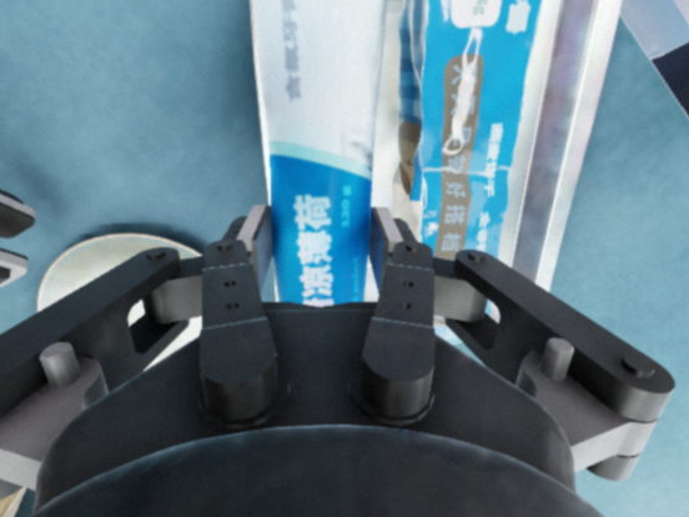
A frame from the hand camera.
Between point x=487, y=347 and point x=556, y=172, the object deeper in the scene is point x=556, y=172.
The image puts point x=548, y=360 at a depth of 0.080 meters.
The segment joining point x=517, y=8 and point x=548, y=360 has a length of 0.147 meters.
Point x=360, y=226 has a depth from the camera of 0.150 meters.
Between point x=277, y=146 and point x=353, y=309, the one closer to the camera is point x=353, y=309.
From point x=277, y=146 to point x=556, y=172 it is 0.170 meters.
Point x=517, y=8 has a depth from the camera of 0.149 meters.
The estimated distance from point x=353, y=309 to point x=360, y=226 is 0.064 meters.
